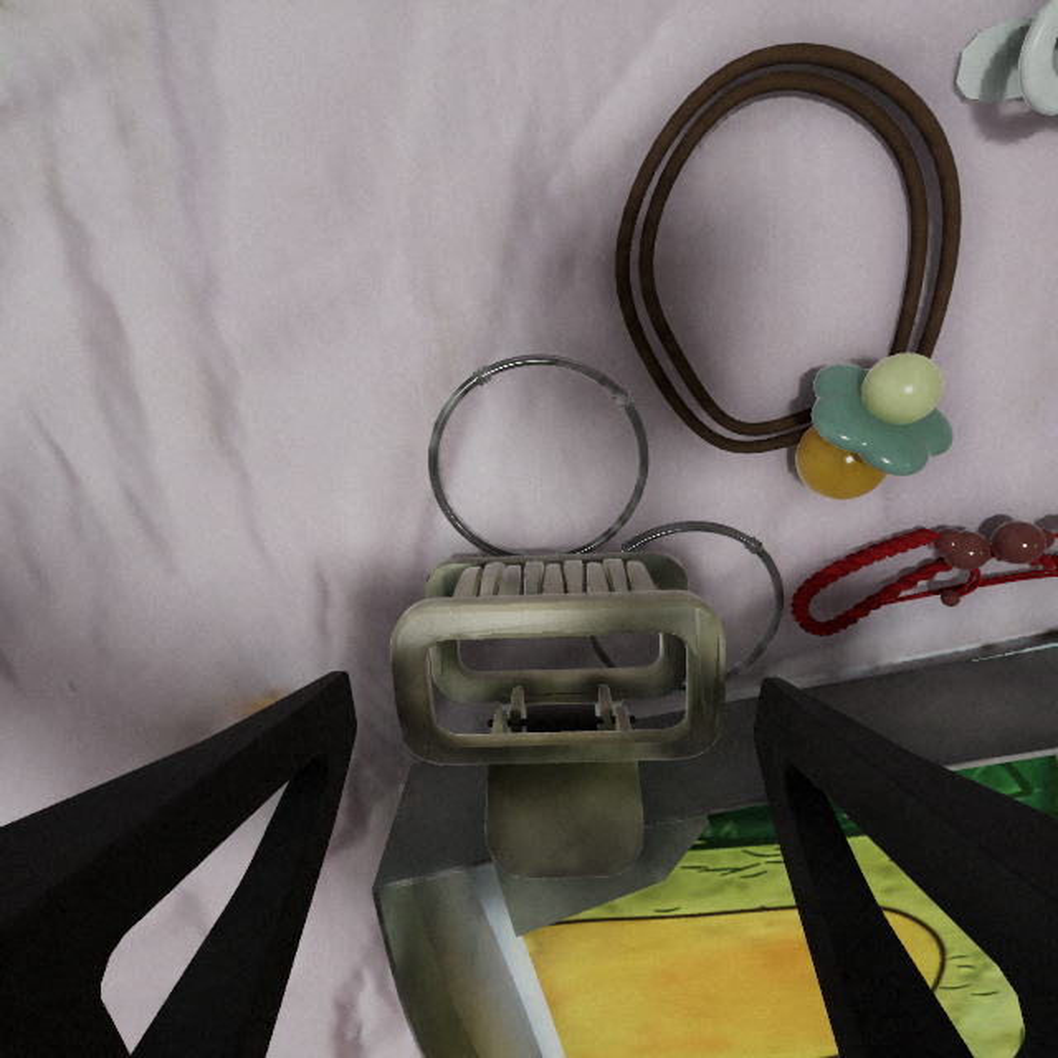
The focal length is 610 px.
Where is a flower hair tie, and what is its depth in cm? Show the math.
Position in the image: (898, 442)
Opposite edges: (615, 263), (955, 276)
Span in pixels = √((955 - 615)² + (276 - 263)²) = 340 px
Actual span ≈ 6.0 cm
Distance from the camera = focal length × actual span / span in pixels = 610 × 6.0 / 340 = 10.8 cm
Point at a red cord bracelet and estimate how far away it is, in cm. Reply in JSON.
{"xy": [956, 549], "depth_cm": 12.8}
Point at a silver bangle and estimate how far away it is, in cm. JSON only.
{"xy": [620, 399], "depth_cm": 11.9}
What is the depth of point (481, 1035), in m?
0.174
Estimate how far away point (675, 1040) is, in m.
0.199
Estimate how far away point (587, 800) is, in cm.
10.9
